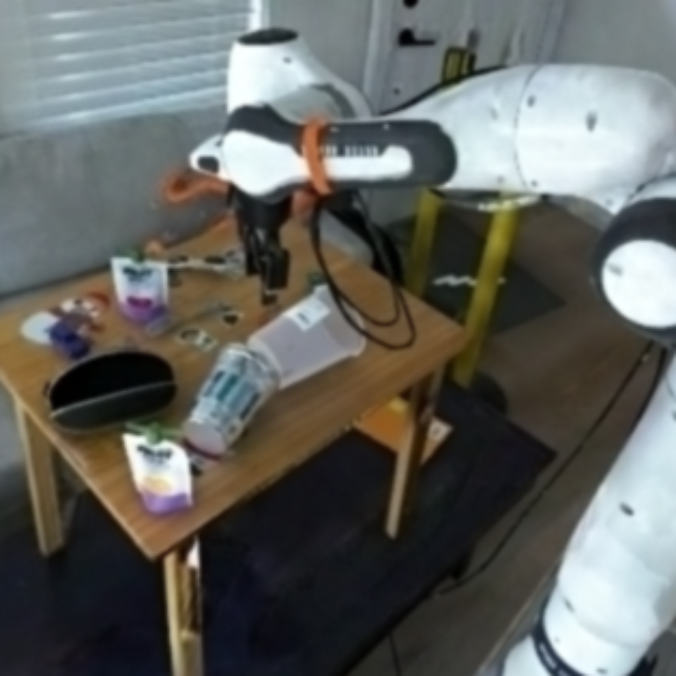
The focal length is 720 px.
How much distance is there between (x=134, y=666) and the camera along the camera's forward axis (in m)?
1.269

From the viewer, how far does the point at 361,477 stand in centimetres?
161.5

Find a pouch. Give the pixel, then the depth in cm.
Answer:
(149, 449), 81.7 cm

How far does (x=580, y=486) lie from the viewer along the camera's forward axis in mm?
2179

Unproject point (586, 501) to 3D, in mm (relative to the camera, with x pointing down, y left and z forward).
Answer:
(469, -722, 2138)

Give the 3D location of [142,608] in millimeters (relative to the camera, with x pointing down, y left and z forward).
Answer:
(486, 353, 1346)

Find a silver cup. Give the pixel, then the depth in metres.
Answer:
(226, 413), 0.908 metres

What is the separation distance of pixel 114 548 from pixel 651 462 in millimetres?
1100

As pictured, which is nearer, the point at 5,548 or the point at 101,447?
the point at 101,447

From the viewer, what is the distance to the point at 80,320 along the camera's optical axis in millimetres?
1115

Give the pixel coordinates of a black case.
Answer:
(93, 385)

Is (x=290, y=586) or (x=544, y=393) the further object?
(x=544, y=393)

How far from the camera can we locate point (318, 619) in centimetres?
136.1

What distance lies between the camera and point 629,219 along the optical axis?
508 millimetres

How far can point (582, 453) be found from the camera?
2277 millimetres

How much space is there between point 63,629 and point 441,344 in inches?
32.63

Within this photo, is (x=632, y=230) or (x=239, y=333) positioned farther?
(x=239, y=333)

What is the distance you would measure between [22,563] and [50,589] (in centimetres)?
8.3

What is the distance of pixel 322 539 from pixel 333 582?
0.311 ft

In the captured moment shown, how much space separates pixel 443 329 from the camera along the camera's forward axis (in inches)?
46.34
